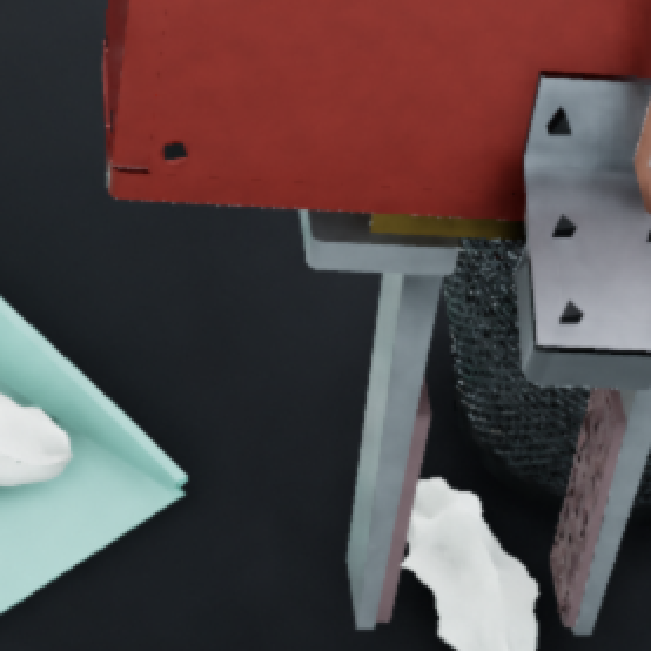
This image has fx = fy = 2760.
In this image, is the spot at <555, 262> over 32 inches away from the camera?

no

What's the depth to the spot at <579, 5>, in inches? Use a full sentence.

The image puts the spot at <579, 5> at a depth of 17.4 inches.

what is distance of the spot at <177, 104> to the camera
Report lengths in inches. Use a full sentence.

The z-distance from the camera to the spot at <177, 104> is 17.6 inches.

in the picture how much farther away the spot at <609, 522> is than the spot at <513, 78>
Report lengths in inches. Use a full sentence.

The depth of the spot at <609, 522> minus the depth of the spot at <513, 78> comes out to 3.1 inches.

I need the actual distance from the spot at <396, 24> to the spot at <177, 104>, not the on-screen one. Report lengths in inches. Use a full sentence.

The segment joining the spot at <396, 24> and the spot at <177, 104> has a length of 1.5 inches.

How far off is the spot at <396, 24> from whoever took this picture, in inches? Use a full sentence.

The distance from the camera to the spot at <396, 24> is 17.4 inches.

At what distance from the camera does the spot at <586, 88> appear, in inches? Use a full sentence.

From the viewpoint of this photo, the spot at <586, 88> is 17.7 inches away.

